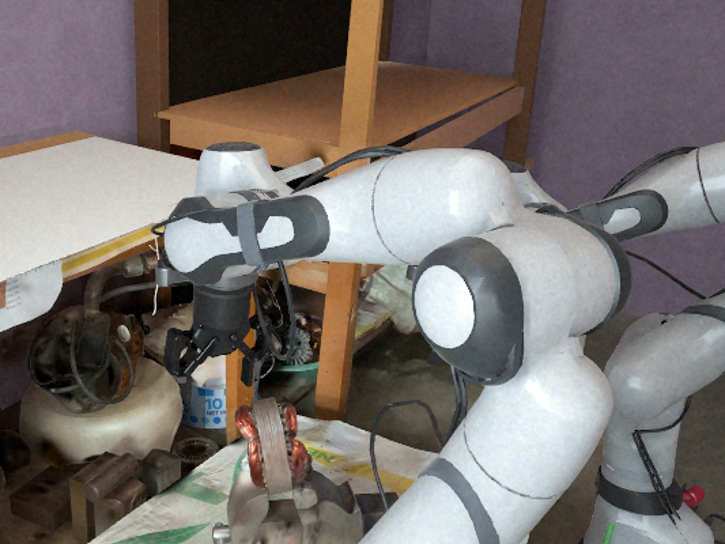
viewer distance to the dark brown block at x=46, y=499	1.74 metres.
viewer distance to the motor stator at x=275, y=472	1.39 metres.
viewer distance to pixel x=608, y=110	3.29 metres.
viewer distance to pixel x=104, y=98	2.16 metres.
